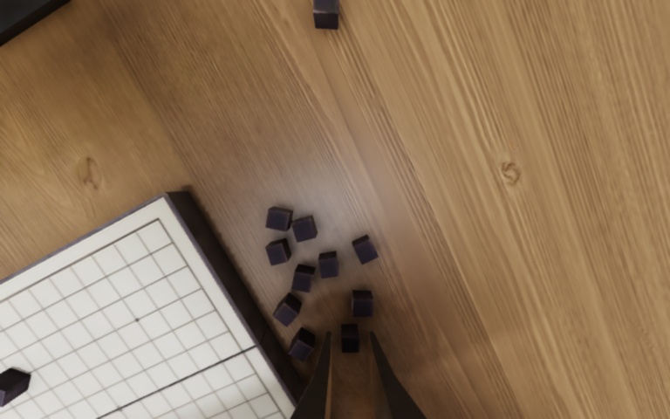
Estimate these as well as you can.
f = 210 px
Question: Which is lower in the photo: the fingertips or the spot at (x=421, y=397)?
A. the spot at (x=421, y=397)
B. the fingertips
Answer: A

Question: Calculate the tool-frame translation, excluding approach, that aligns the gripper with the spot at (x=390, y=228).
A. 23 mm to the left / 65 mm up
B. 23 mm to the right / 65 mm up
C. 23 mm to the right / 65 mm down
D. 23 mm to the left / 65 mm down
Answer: B

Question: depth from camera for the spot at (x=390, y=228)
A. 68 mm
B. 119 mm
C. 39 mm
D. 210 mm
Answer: B

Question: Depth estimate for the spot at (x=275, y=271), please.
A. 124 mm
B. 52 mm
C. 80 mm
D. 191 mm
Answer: A

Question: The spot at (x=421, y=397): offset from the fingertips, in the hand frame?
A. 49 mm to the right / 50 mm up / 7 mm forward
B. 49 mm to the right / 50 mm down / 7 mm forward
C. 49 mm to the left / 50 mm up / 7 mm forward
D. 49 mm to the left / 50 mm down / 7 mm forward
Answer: B

